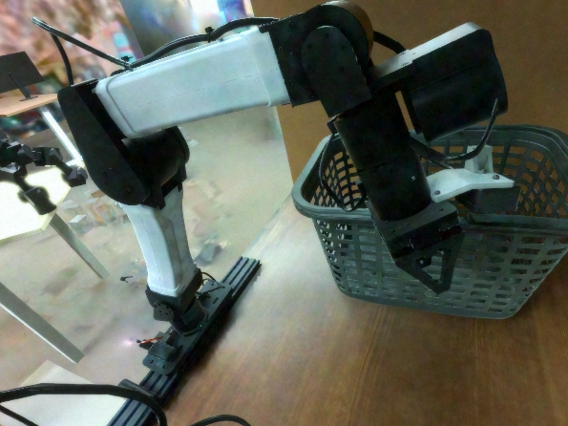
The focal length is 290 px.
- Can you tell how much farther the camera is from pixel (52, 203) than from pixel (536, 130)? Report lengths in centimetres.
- 81.7 centimeters.
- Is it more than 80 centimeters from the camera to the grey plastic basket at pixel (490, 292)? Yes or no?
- No.
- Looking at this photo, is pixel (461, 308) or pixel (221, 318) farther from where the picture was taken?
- Pixel (221, 318).
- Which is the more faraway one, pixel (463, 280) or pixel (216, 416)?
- Pixel (463, 280).
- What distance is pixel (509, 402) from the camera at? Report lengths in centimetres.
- 38.8 centimeters.
